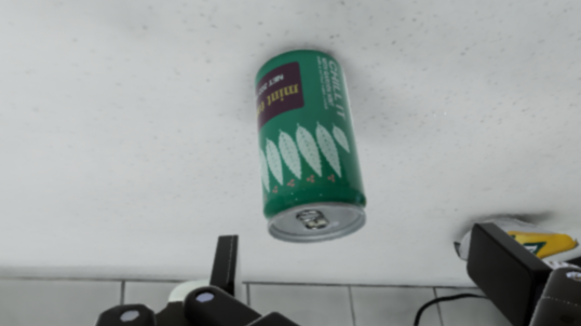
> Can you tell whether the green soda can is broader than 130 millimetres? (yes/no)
no
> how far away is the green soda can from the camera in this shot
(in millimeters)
~232 millimetres
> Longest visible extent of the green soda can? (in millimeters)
~113 millimetres
